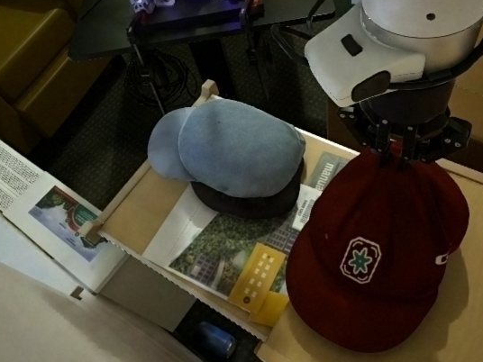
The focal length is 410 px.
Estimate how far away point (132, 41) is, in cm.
85.4
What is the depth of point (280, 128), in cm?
67.2
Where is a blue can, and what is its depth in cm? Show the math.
Pixel: (215, 336)
Edges: (195, 329), (233, 350)
Size in the image = sqrt((233 - 195)^2 + (350 - 329)^2) = 43 px
True size ≈ 12.9 cm
Depth = focal length * true size / size in the image = 410 * 12.9 / 43 = 123.0 cm
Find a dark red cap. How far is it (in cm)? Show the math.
Pixel: (343, 276)
Edges: (310, 213), (441, 280)
Size in the image = sqrt((441 - 310)^2 + (280 - 213)^2) = 147 px
True size ≈ 17.6 cm
Depth = focal length * true size / size in the image = 410 * 17.6 / 147 = 49.1 cm
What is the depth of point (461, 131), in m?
0.39
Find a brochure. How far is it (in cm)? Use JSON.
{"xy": [203, 261], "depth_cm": 64.7}
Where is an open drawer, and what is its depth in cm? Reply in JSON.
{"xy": [131, 227], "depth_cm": 70.0}
